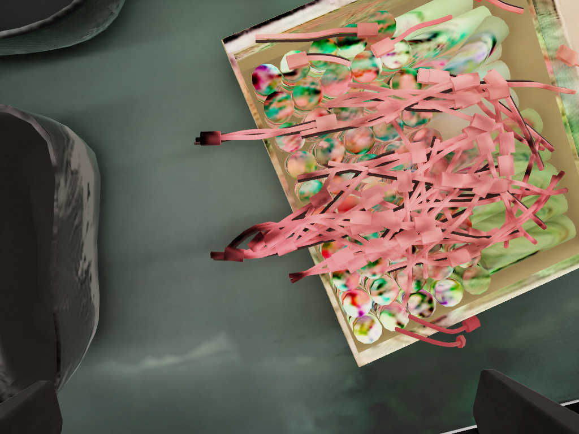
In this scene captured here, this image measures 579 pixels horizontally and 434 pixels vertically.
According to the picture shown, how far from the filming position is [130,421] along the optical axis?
274 mm

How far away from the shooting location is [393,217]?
186 millimetres

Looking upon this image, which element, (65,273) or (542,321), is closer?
(65,273)

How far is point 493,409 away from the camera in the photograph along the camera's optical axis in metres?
0.10

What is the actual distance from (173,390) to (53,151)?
0.16m

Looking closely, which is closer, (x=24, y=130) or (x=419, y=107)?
(x=419, y=107)

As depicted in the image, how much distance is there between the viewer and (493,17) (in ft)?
0.69

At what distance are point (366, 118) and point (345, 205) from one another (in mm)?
42

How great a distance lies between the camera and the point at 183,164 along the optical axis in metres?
0.25

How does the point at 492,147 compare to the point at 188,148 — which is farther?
the point at 188,148

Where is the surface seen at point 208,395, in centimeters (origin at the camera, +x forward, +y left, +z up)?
(27.4, 4.9, -10.9)

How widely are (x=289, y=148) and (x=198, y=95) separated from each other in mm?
77

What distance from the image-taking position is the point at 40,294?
25.6 cm

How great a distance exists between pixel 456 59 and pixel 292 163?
9.4 cm

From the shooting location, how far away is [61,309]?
20.0 cm

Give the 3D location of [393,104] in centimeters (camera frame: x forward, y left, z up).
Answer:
(18.9, -4.3, 4.7)

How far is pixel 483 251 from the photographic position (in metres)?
0.23
